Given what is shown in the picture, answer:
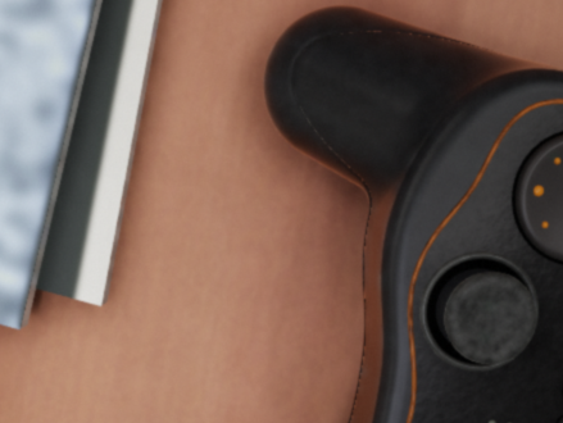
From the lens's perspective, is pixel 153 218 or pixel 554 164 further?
pixel 153 218

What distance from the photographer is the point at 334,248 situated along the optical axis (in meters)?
0.250

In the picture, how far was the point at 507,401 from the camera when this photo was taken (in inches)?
8.11

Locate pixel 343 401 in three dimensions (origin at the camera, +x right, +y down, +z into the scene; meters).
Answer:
(0.015, 0.045, 0.252)

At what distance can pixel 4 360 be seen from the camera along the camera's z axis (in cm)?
25.7

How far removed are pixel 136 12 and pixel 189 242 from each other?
0.055m

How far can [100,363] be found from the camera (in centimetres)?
25.6

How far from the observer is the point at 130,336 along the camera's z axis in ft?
0.836

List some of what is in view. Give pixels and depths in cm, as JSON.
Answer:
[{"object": "magazine", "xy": [126, 8], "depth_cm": 24.4}, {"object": "black gamepad", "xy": [508, 353], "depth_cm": 19.7}]

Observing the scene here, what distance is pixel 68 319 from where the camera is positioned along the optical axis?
256 millimetres

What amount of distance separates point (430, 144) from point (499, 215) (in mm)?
19

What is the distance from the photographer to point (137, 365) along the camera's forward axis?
0.837ft

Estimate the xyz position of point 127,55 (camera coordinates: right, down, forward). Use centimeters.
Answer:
(-3.5, -3.5, 24.5)

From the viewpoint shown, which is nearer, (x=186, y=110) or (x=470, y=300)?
(x=470, y=300)

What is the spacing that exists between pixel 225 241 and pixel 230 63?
4.2cm

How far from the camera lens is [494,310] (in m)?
0.197

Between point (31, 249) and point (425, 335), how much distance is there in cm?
9.4
